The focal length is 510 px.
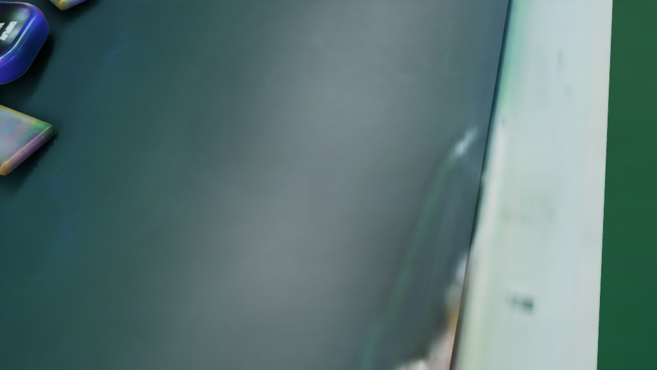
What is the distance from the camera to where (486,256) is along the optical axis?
174 millimetres

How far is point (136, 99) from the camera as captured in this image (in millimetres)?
205

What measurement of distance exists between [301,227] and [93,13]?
0.451 feet

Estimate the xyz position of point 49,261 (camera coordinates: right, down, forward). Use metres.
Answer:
(-0.097, 0.027, 0.176)

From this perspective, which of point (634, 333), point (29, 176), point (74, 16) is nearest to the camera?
point (634, 333)

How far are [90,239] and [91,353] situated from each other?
0.129ft

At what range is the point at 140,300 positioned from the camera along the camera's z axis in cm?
17.1

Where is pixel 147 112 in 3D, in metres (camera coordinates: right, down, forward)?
(-0.072, -0.029, 0.202)

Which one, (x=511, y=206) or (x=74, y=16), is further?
(x=74, y=16)

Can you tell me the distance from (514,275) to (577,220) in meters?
0.033

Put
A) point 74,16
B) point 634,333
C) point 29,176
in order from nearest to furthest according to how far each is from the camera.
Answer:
point 634,333, point 29,176, point 74,16

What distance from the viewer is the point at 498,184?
7.31 inches

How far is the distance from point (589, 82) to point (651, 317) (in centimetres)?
9.3

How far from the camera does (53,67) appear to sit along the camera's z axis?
0.693ft

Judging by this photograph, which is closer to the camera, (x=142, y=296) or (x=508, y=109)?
(x=142, y=296)

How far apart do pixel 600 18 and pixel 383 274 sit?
0.149m

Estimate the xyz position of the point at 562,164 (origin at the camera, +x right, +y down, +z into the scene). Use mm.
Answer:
(87, -8, 189)

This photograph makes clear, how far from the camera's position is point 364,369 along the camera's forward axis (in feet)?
0.531

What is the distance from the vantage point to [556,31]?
21.6cm

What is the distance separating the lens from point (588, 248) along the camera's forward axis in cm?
17.5

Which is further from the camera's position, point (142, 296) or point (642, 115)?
point (642, 115)

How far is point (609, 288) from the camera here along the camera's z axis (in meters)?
0.174

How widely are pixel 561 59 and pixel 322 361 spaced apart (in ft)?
0.505
